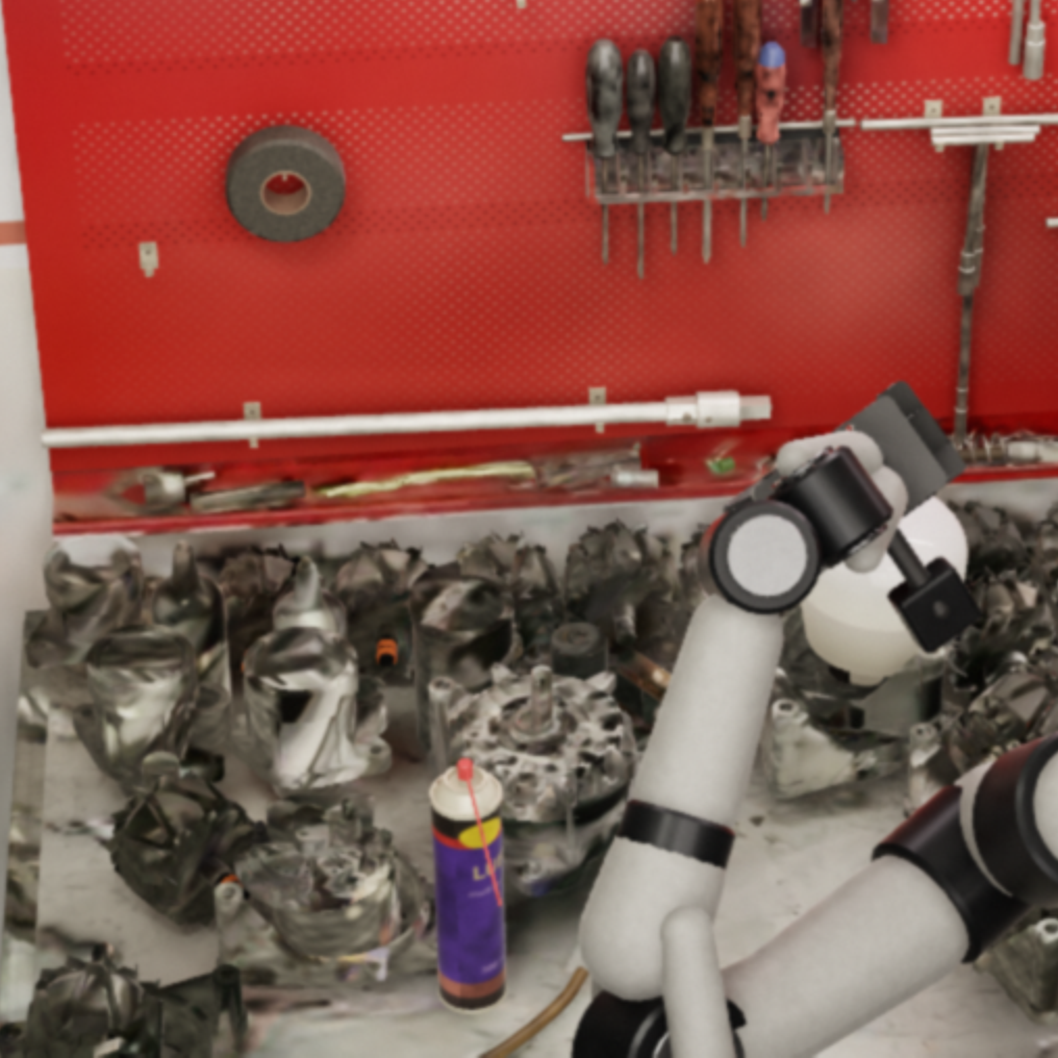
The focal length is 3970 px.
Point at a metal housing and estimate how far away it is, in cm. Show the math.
Pixel: (148, 734)
Endpoints: (72, 722), (228, 693)
Apparent size = √((228 - 72)² + (722 - 693)²) = 159 px
Physical size ≈ 12.0 cm
Distance from the camera = focal length × physical size / apparent size = 3970 × 12.0 / 159 = 299.6 cm
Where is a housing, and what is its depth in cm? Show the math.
Pixel: (340, 888)
Endpoints: (325, 794), (325, 989)
Apparent size = 989 - 794 = 195 px
Physical size ≈ 13.7 cm
Distance from the camera = focal length × physical size / apparent size = 3970 × 13.7 / 195 = 278.9 cm
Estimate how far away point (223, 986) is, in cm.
266.4
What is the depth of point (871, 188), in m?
2.918
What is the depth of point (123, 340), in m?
2.915
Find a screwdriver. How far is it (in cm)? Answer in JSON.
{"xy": [767, 90], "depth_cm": 282.3}
